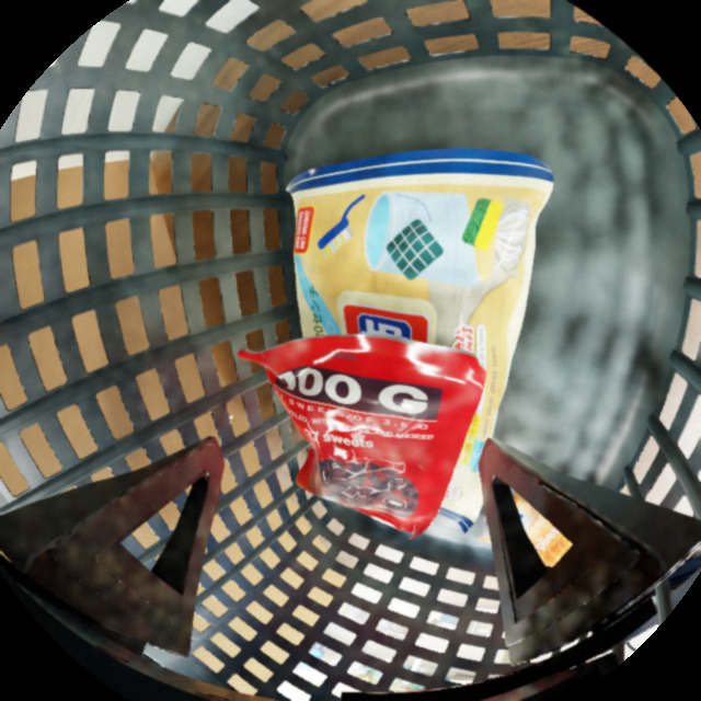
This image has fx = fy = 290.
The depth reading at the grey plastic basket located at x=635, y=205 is 74 mm.
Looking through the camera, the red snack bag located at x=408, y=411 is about 109 mm away.
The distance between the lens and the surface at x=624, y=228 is 82 mm.
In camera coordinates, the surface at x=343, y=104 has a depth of 127 mm.
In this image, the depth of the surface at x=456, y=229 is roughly 92 mm.
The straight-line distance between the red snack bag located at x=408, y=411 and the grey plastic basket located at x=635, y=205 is 152 mm.
